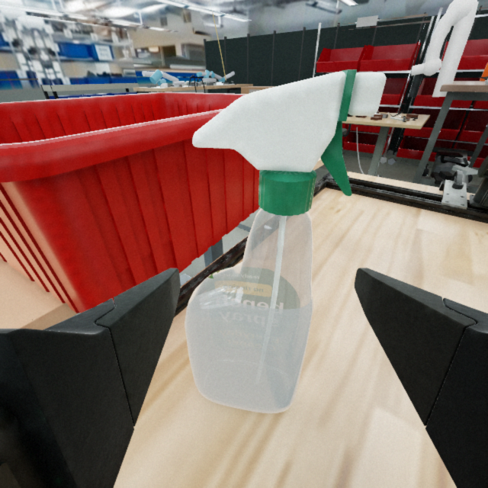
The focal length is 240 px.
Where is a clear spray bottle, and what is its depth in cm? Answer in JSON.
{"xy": [264, 307], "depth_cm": 16.3}
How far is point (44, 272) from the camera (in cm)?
28.2
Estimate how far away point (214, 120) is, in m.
0.119
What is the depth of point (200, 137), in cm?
12.4
